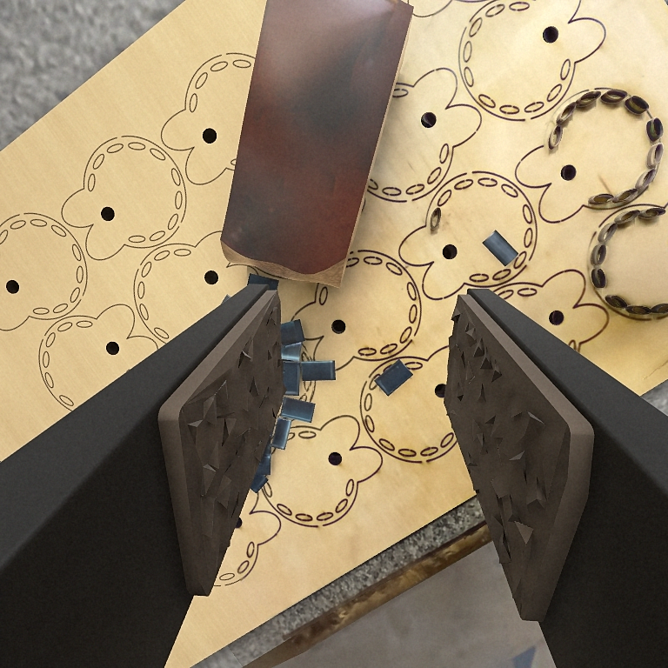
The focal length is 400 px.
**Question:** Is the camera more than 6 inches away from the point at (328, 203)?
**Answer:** Yep

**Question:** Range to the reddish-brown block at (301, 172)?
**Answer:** About 8.5 inches

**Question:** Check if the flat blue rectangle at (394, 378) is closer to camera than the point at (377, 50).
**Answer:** Nope

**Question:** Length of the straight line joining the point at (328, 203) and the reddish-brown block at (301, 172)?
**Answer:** About 0.9 inches

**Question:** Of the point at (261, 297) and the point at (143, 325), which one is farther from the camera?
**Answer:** The point at (143, 325)

